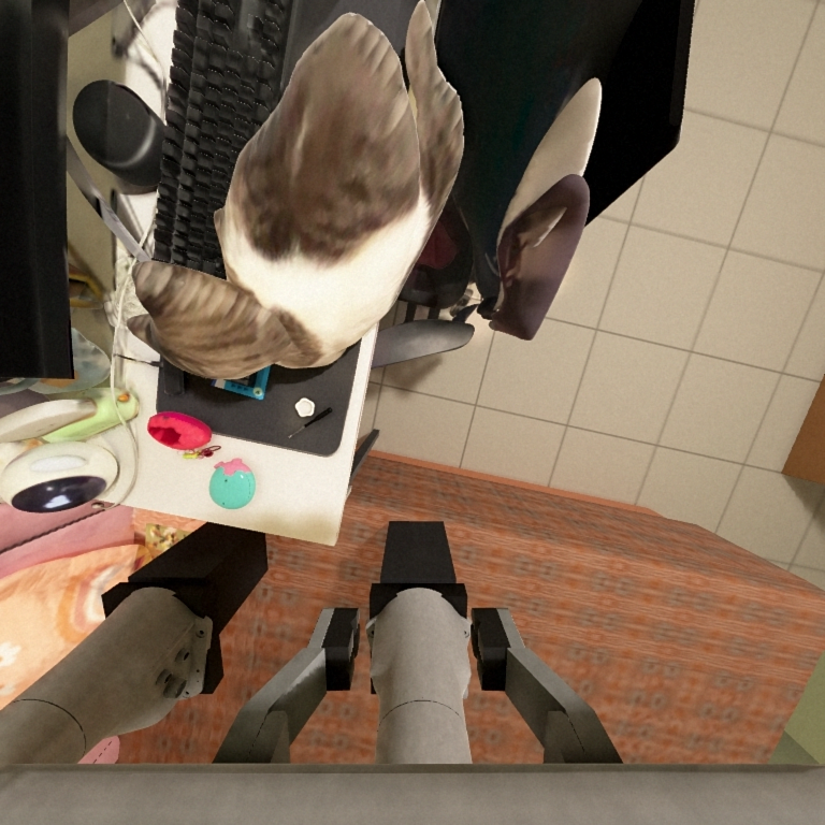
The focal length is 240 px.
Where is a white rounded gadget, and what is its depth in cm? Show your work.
Position in the image: (41, 476)
Edges: (53, 442), (62, 510)
Size in the image = √((62 − 53)² + (510 − 442)²) = 69 px
Actual size ≈ 9.8 cm
Depth = focal length × actual size / size in the image = 240 × 9.8 / 69 = 34.1 cm
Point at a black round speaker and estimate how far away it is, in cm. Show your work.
Position in the image: (116, 133)
Edges: (96, 161), (149, 107)
Size in the image = √((149 − 96)² + (161 − 107)²) = 76 px
Actual size ≈ 9.8 cm
Depth = focal length × actual size / size in the image = 240 × 9.8 / 76 = 30.9 cm
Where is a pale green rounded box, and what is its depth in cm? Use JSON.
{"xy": [87, 418], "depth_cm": 35.4}
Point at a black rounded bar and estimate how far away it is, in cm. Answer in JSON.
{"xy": [174, 375], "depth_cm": 38.0}
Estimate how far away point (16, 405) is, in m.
0.35
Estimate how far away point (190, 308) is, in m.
0.22
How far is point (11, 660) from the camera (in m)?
0.39
